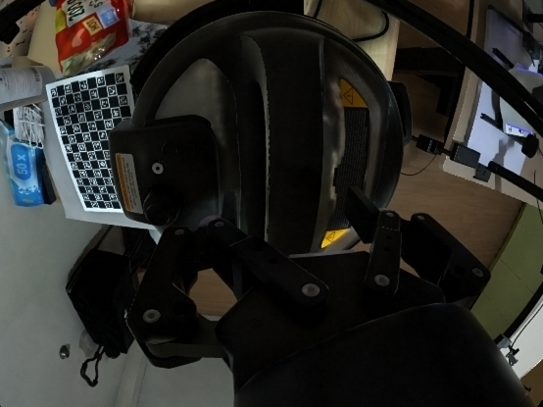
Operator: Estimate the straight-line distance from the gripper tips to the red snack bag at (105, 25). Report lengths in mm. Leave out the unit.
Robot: 413
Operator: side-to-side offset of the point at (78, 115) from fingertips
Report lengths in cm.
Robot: 34.2 left
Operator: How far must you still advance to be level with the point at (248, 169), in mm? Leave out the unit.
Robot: 23
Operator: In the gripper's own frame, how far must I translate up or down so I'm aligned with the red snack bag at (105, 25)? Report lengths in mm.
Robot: 203 up
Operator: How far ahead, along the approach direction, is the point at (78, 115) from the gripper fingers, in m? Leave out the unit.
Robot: 0.257
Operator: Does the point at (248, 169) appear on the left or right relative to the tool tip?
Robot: left
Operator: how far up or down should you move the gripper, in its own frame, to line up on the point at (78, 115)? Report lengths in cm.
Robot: 4.9 up
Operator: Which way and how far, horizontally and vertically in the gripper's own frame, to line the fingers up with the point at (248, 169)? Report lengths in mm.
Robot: 29 left and 13 up
